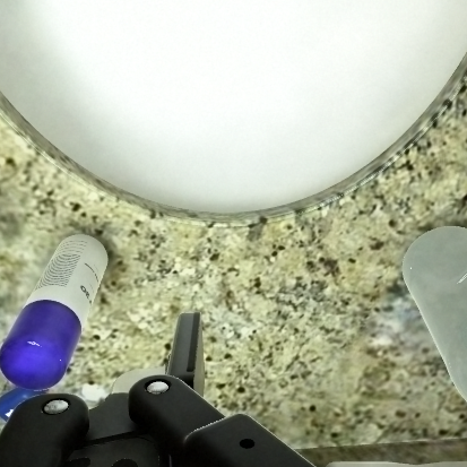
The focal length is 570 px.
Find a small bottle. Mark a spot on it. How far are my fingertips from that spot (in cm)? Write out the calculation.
Where the fingertips would meet: at (337, 325), depth ≈ 17.0 cm
Small bottle: at (77, 268), depth ≈ 35.5 cm
Ahead = object depth - fingertip depth = 35.5 - 17.0 = 18.5 cm
Right of the fingertips ≈ -12.6 cm
Down from the fingertips ≈ -0.1 cm
Straight-line distance = √(ahead² + right² + down²) = √(18.5² + (-12.6)² + (-0.1)²) = 22.4 cm
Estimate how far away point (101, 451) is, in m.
0.11
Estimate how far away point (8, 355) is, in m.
0.29
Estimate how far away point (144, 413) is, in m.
0.11
